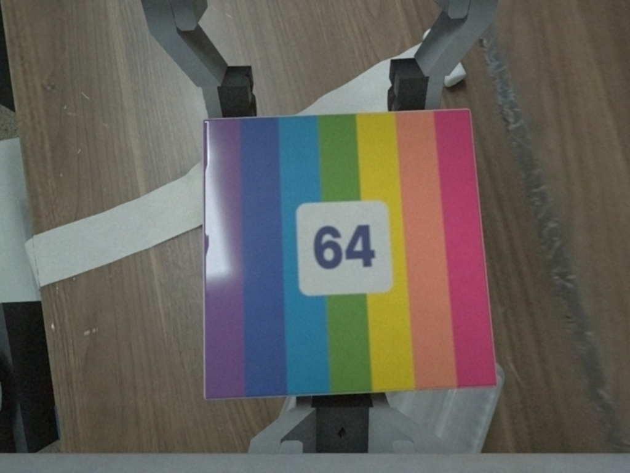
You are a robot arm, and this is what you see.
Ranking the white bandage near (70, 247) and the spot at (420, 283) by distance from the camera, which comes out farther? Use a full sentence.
Looking at the white bandage near (70, 247) and the spot at (420, 283), the one further back is the white bandage near (70, 247).

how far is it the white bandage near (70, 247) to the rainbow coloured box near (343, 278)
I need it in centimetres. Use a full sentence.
The distance from the white bandage near (70, 247) to the rainbow coloured box near (343, 278) is 36.0 cm.

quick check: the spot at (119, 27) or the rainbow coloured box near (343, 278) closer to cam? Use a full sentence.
Weighing the spot at (119, 27) against the rainbow coloured box near (343, 278) for camera distance, the nearer is the rainbow coloured box near (343, 278).

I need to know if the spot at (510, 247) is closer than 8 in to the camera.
No

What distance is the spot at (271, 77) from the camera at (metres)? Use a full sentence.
From the lens, the spot at (271, 77) is about 0.416 m away.

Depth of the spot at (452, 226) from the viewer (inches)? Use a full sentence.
In camera coordinates, the spot at (452, 226) has a depth of 4.9 in.

